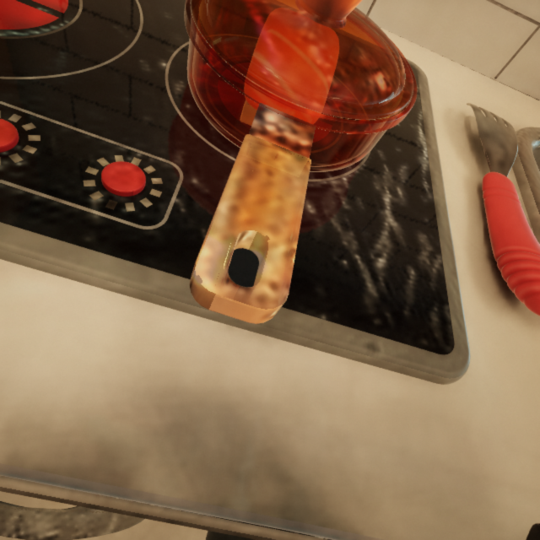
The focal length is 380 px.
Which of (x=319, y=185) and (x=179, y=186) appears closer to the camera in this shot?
(x=179, y=186)

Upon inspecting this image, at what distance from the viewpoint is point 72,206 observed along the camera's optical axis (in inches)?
4.16

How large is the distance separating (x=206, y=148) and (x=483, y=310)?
117 mm

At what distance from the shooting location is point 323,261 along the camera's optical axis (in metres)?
0.124

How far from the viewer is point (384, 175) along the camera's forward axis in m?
0.159

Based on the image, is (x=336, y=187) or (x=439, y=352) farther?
(x=336, y=187)

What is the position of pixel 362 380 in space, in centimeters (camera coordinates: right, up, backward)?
(2.7, -3.2, -11.1)

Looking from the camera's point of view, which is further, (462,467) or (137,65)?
(137,65)

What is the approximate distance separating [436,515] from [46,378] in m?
0.101

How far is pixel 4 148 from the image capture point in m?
0.107

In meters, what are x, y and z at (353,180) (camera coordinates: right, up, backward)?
(0.033, 0.035, -0.151)

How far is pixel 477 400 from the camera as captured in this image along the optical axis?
4.73 inches

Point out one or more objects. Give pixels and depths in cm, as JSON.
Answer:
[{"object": "amber clear pot", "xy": [264, 228], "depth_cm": 8.9}, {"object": "red handled fork", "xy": [495, 136], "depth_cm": 19.2}]

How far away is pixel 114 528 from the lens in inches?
7.58

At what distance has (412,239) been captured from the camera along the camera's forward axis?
0.471ft

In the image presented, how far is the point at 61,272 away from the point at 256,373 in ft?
0.186

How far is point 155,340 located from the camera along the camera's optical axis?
0.322ft

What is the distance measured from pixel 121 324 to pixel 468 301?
0.120 meters
